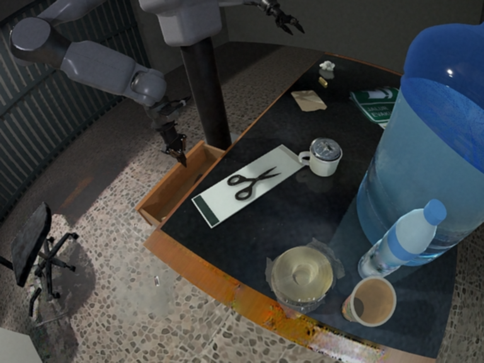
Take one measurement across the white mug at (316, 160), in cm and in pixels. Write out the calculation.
Real span ≈ 9.8 cm
Opposite edges: (298, 160), (338, 162)
Span in pixels = √((338 - 298)² + (162 - 160)²) = 40 px
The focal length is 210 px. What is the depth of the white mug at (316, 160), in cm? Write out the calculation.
Distance = focal length × real span / span in pixels = 210 × 9.8 / 40 = 51.5 cm
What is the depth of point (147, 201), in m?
0.639
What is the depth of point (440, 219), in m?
0.171
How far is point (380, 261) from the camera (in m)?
0.279
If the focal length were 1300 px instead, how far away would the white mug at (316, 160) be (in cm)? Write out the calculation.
Distance = focal length × real span / span in pixels = 1300 × 9.8 / 40 = 318.5 cm
